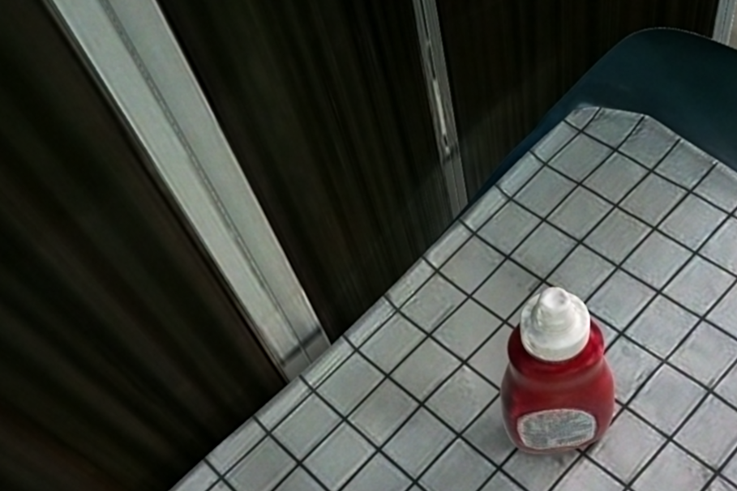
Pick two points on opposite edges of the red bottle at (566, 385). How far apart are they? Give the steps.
Real size ≈ 7.2 cm
Opposite edges: (500, 390), (613, 382)
Apparent size = √((613 - 500)² + (390 - 382)²) = 113 px
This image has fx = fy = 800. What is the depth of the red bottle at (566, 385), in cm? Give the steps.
Depth = focal length · real size / apparent size = 800 · 7.2 / 113 = 51.0 cm
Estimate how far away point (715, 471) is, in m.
0.540
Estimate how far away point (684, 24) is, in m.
1.190
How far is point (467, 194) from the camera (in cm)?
123.7
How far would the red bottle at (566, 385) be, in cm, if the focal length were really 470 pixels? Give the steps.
Depth = focal length · real size / apparent size = 470 · 7.2 / 113 = 29.9 cm
